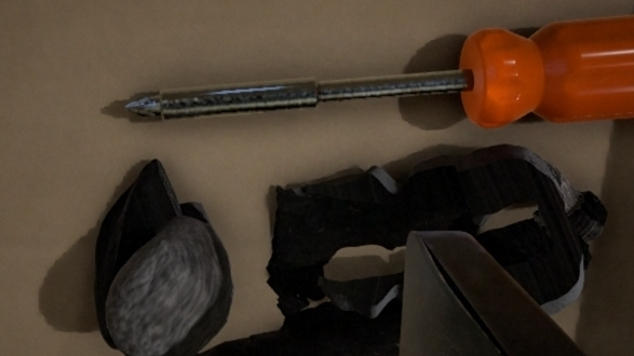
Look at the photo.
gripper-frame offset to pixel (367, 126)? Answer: Right by 51 mm, then down by 10 mm, then forward by 156 mm
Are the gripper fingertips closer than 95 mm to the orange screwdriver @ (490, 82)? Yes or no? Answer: No
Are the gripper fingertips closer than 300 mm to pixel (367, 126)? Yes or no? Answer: Yes
